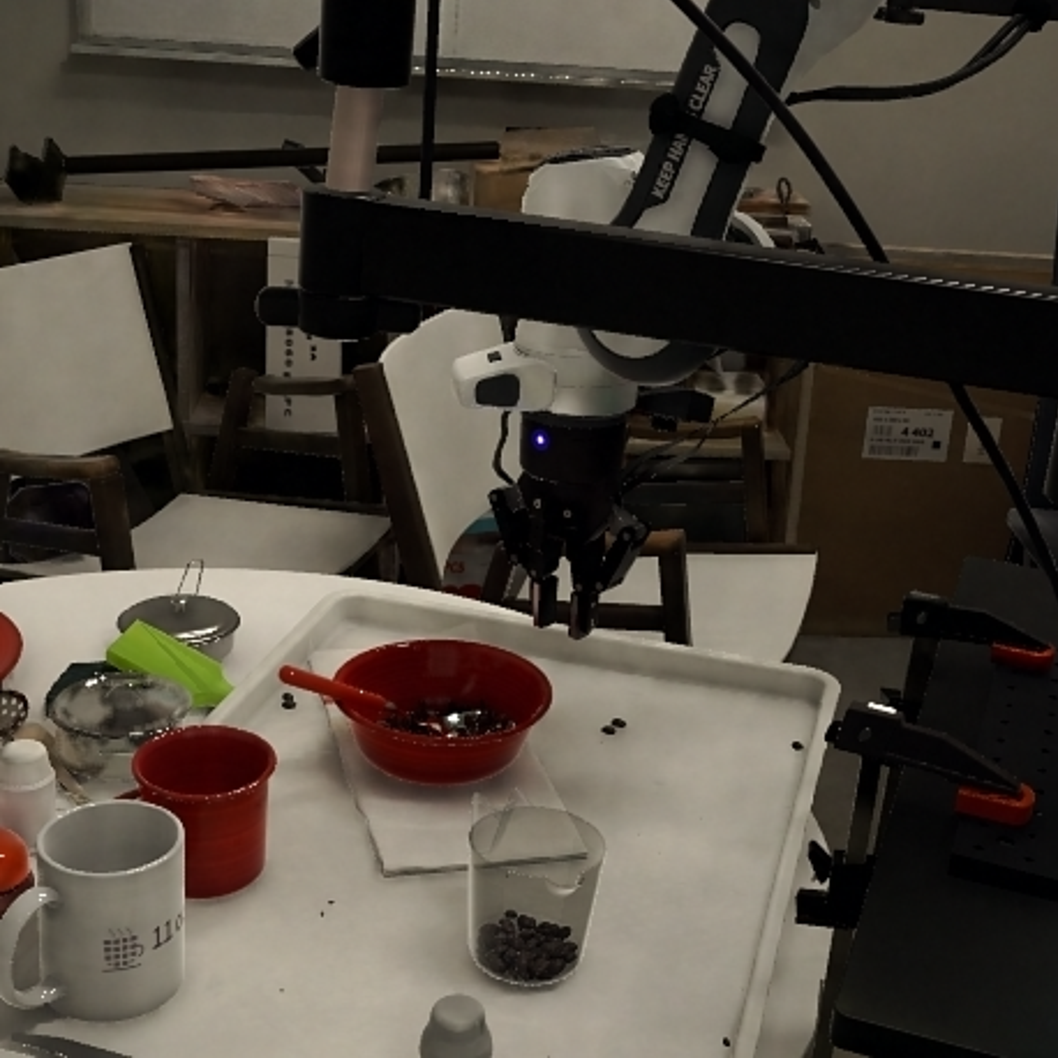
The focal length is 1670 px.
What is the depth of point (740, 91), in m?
0.981
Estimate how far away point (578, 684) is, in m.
1.395
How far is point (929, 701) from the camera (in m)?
1.041
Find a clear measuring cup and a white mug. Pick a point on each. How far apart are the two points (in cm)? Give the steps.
Clear measuring cup: pixel (511, 865), depth ~ 105.1 cm
White mug: pixel (84, 915), depth ~ 92.3 cm
Gap across the image ~ 23.0 cm
Depth gap = 105.1 - 92.3 = 12.8 cm
Total distance = sqrt(gap across the image**2 + depth gap**2) = sqrt(23.0**2 + 12.8**2) = 26.3 cm
